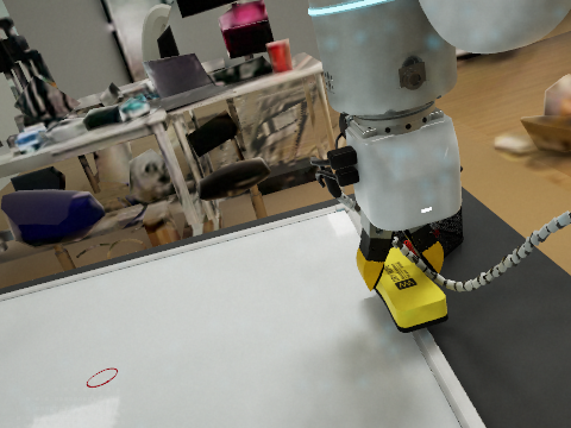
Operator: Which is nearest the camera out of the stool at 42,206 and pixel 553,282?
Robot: Pixel 553,282, by the look of it.
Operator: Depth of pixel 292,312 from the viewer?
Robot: Maybe 22.5 inches.
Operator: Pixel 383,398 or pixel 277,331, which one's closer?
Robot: It looks like pixel 383,398 is nearer.
